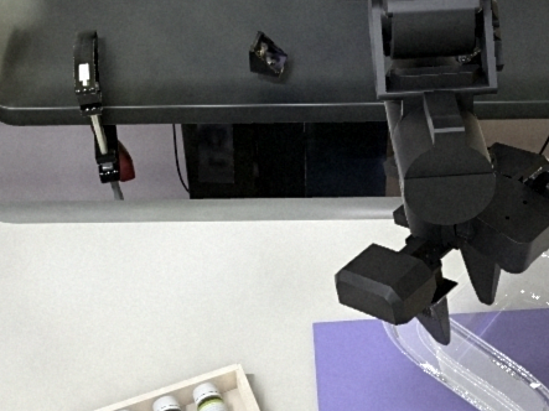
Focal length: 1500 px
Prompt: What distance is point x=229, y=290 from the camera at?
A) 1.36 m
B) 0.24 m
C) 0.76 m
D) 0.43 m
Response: A

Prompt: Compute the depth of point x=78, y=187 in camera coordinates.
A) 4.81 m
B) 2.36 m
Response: B

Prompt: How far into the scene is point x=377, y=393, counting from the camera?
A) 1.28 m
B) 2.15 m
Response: A

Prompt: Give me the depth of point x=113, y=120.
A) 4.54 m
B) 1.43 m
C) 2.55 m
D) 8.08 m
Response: B

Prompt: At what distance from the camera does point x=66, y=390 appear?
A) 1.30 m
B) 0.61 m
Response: A

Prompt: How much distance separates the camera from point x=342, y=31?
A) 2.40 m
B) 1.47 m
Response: B

